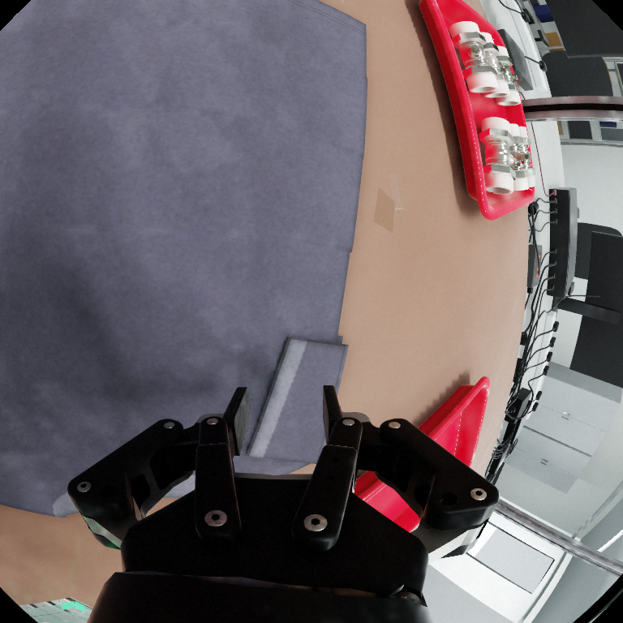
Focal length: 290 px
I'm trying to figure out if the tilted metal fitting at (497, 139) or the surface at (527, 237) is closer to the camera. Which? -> The tilted metal fitting at (497, 139), I think.
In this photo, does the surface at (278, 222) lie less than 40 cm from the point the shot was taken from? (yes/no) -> yes
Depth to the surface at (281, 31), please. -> Somewhere near 13.5 cm.
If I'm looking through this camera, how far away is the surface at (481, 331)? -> Estimated at 39.8 cm.
